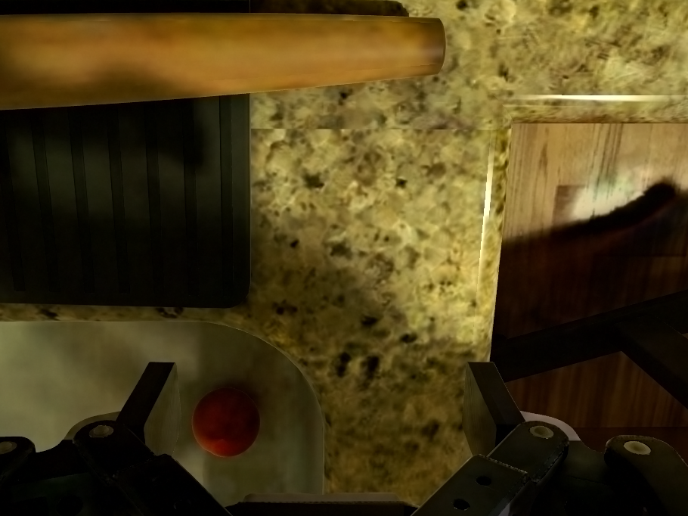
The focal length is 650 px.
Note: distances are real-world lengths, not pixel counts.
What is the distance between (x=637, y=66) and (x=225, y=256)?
9.38 inches

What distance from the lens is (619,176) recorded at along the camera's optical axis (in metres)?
1.307

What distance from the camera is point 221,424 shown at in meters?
0.596

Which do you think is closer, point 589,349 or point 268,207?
point 268,207

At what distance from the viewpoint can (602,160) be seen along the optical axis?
1.296 m

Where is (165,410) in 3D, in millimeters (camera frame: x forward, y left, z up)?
(167, 47, -40)

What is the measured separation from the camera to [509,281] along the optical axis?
135.6cm

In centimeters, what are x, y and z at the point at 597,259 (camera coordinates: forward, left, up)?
(135.3, -51.8, -0.5)

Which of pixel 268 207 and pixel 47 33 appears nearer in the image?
pixel 47 33

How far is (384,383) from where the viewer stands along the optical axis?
39.4 centimetres

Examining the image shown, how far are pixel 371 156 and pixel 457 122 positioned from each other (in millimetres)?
49

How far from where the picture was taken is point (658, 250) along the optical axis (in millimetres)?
1354

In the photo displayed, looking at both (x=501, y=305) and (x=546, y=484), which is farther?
(x=501, y=305)

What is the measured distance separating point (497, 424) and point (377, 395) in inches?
9.89

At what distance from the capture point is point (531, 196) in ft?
4.291

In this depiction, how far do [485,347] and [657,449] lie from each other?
260 mm

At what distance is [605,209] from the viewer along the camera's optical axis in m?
1.324
